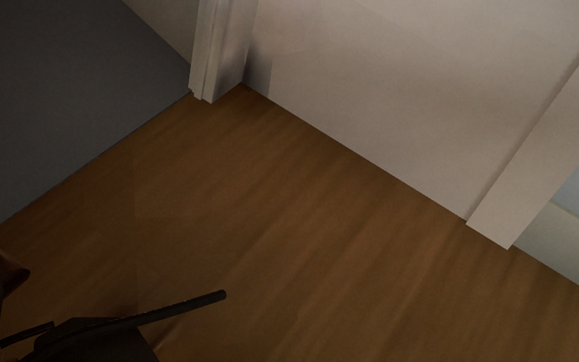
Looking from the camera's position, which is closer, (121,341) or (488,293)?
(121,341)

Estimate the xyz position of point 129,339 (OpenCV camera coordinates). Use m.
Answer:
(-0.089, 0.089, 0.345)

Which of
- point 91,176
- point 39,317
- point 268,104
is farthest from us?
point 268,104

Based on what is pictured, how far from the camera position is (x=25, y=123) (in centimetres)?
143.4

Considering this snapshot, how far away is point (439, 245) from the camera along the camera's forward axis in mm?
1491

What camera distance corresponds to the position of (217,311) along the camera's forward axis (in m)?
1.23

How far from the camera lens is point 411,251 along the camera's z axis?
1.46 metres

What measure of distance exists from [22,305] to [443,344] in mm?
845

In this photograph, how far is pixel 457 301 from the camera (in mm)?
1388

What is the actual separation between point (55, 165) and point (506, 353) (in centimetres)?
107.2

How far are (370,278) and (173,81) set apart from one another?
0.74 metres

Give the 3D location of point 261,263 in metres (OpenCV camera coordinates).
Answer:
(-0.060, 0.178, 1.335)

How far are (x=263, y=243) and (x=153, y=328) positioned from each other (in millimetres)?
314

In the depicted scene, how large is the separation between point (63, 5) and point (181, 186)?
2.345 feet

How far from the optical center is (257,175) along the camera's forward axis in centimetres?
150.6

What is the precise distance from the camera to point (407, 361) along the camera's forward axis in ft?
4.12

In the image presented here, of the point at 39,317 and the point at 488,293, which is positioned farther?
the point at 488,293

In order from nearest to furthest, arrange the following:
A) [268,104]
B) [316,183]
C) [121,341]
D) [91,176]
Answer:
1. [121,341]
2. [91,176]
3. [316,183]
4. [268,104]

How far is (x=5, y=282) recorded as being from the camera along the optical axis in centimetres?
42.0

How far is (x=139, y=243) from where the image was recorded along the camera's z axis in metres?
1.30

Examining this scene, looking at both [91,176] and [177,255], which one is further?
[91,176]

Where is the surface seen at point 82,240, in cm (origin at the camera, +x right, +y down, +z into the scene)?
(-42.5, 12.2, 126.8)

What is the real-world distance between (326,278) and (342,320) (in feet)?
0.34
